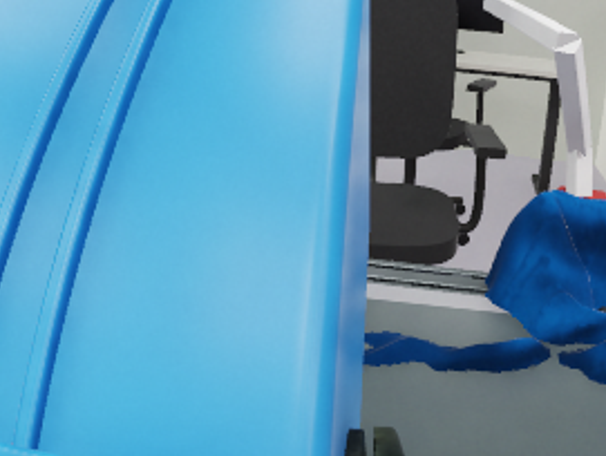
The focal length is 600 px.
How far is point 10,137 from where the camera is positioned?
8.8 centimetres

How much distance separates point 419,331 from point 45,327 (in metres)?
0.441

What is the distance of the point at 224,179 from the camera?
0.079 meters

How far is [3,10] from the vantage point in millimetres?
105

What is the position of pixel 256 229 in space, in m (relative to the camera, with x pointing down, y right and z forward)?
(0.000, -0.006, 0.075)

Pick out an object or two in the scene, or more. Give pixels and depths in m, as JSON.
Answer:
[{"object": "blue bin", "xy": [74, 133], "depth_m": 0.086}]

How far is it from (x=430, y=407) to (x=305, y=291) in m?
0.353

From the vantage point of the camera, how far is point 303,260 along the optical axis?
0.072 metres

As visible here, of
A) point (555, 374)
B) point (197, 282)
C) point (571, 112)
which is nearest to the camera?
point (197, 282)

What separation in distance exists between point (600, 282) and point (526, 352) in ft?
0.462

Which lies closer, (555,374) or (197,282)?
(197,282)

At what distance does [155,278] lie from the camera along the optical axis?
7.3 cm

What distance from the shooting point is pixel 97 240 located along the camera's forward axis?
3.01 inches

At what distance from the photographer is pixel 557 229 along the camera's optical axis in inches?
19.17

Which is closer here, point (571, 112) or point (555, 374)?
point (555, 374)

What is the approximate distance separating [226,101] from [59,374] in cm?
4.4

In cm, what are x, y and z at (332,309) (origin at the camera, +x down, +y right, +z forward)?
(1.0, 0.3, 7.0)

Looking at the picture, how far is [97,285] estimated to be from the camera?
0.240 ft
